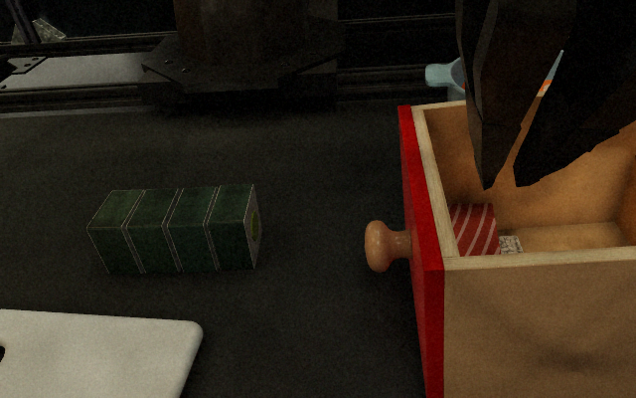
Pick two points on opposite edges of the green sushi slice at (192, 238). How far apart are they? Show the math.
Physical span ≈ 5.0 cm
Edges: (191, 188), (194, 272)
Span in pixels = √((194 - 191)² + (272 - 188)²) = 84 px
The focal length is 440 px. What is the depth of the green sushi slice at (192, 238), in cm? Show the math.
Distance = focal length × physical span / span in pixels = 440 × 5.0 / 84 = 26.2 cm
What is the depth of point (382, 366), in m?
0.21
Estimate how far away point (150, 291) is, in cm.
25.7
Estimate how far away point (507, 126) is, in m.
0.15
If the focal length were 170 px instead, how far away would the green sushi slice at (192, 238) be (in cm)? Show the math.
Distance = focal length × physical span / span in pixels = 170 × 5.0 / 84 = 10.1 cm
